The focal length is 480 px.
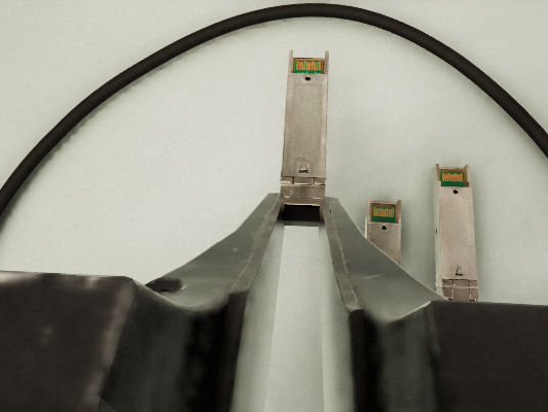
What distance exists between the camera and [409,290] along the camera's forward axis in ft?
0.261

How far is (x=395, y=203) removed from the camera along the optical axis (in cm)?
19.9

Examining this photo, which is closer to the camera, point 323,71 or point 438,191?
point 323,71

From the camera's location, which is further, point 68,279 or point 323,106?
point 323,106

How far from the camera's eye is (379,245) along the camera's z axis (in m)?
0.189

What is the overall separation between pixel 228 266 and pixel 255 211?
0.123 feet

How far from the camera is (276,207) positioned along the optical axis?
13.0 cm

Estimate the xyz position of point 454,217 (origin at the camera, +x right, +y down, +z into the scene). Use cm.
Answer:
(7.1, 0.5, 18.9)

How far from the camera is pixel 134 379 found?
3.8 centimetres

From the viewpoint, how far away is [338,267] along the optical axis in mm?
93

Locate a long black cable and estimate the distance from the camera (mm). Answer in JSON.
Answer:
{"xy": [44, 146], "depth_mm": 214}

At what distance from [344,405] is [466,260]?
12.9cm

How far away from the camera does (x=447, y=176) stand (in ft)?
0.645

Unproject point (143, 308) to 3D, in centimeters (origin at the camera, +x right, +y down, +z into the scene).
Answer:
(-1.0, 0.8, 3.9)

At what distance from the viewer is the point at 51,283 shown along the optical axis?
37mm

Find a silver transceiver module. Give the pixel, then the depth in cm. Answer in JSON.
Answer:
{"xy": [311, 78], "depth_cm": 15.8}

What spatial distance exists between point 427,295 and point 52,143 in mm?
189

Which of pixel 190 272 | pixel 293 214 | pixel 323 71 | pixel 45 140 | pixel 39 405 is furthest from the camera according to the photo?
pixel 45 140
